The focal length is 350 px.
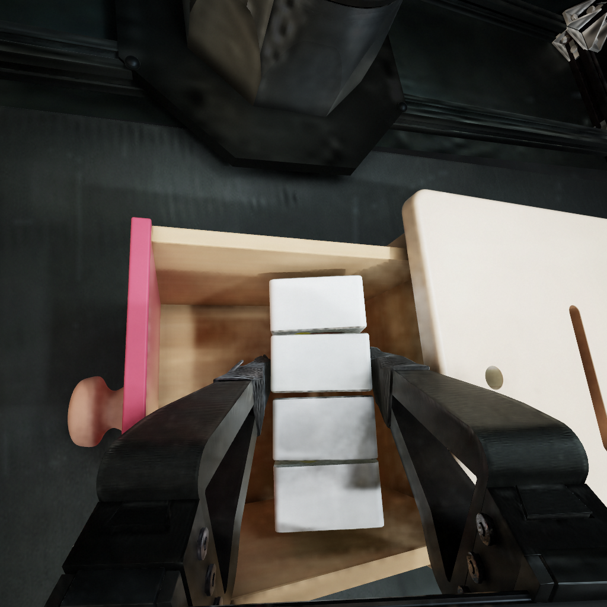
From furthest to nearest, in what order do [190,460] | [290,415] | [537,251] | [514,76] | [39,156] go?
[514,76] > [39,156] > [537,251] > [290,415] > [190,460]

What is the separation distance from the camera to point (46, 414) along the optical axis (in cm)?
16.5

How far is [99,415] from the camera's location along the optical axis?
119 millimetres

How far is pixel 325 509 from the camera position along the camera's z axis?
11.8 centimetres

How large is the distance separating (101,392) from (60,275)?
9.2 centimetres

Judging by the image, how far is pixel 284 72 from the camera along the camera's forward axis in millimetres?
204

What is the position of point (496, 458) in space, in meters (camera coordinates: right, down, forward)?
(0.036, 0.029, 0.066)

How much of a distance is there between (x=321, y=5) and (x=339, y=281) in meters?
0.142

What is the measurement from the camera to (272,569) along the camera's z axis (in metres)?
0.107

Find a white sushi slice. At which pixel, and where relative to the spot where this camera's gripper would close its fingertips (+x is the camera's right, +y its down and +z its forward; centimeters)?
(301, 359), offset (-0.7, -0.3, -1.7)

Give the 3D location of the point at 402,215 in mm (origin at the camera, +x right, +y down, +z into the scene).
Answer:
(39, -35, 139)

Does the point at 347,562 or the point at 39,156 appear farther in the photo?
the point at 39,156

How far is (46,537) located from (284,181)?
0.759ft

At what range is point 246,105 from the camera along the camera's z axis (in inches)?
8.79

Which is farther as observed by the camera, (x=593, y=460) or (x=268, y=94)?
(x=268, y=94)

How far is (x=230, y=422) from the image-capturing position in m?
0.088

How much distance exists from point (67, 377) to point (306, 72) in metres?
0.211

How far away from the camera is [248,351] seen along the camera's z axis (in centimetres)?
19.1
